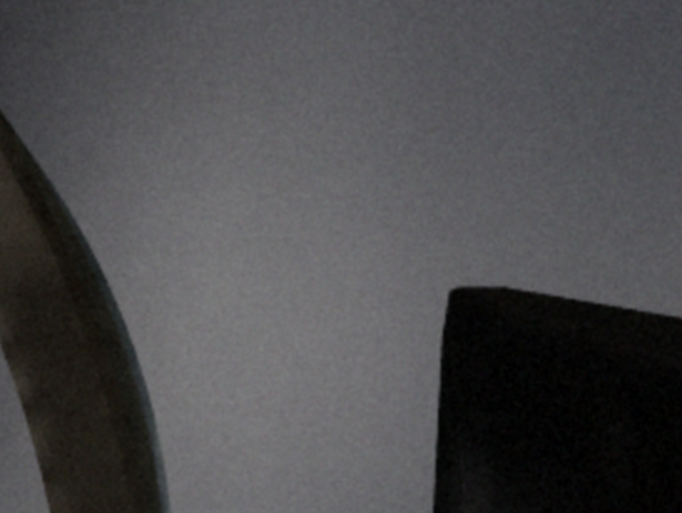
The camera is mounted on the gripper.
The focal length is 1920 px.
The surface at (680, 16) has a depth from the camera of 15.5 centimetres.
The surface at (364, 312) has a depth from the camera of 15.7 centimetres.
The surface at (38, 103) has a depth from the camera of 14.6 centimetres.
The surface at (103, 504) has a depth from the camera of 6.4 centimetres.
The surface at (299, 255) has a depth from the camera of 15.4 centimetres.
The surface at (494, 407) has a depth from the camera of 6.1 centimetres.
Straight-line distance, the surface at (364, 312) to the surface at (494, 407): 9.6 centimetres.
